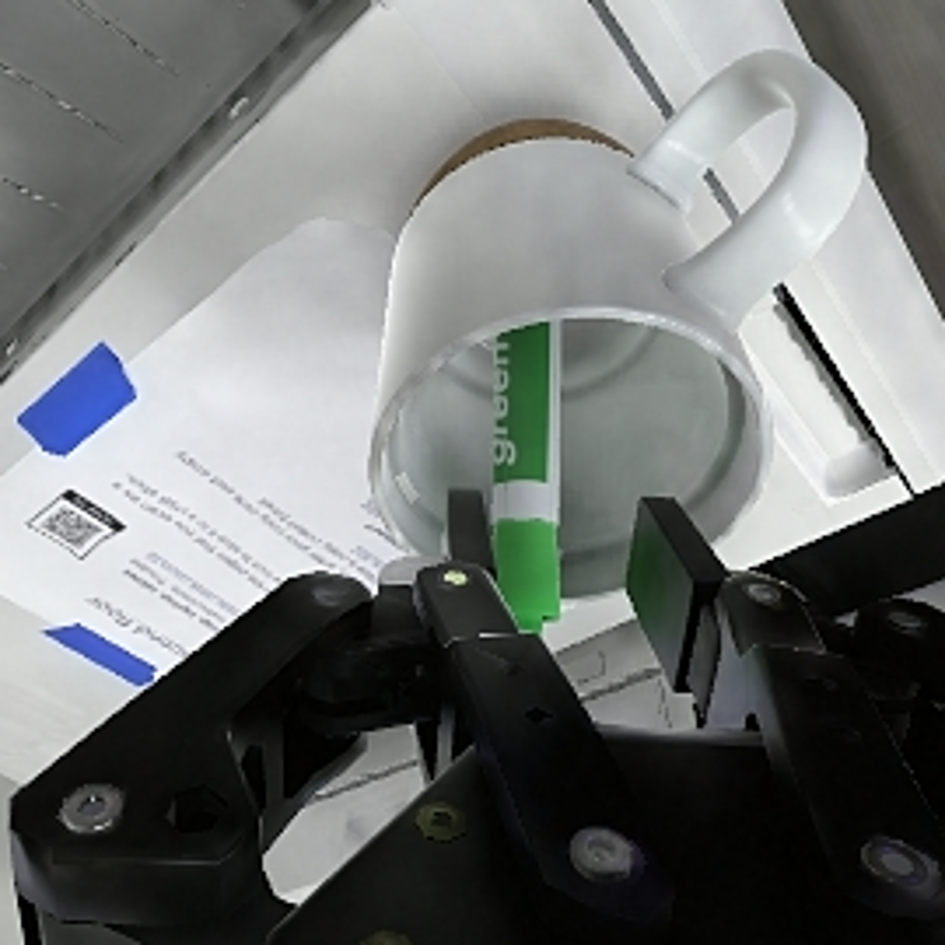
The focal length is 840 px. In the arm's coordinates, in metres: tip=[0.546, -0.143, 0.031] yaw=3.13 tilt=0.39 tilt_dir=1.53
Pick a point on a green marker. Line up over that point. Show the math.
Green marker: pixel (519, 393)
Where the gripper would land: (535, 376)
Offset right in the picture ≈ -0.004 m
Offset up in the picture ≈ -0.003 m
Picture right, in the arm's axes = (cos(yaw), sin(yaw)) = (cos(3.13), sin(3.13)) = (-1.000, 0.012)
Picture up, in the arm's axes = (-sin(yaw), cos(yaw)) = (-0.012, -1.000)
Move = offset right * picture right + offset up * picture up = -0.004 * (-1.000, 0.012) + (-0.003) * (-0.012, -1.000) = (0.004, 0.003) m
New position = tip + move = (0.546, -0.143) + (0.004, 0.003) = (0.550, -0.140) m
Distance to move = sqrt(0.004^2 + 0.003^2) = 0.005 m
Lined up before moving (within 0.02 m)? 0.005 < 0.02, so yes
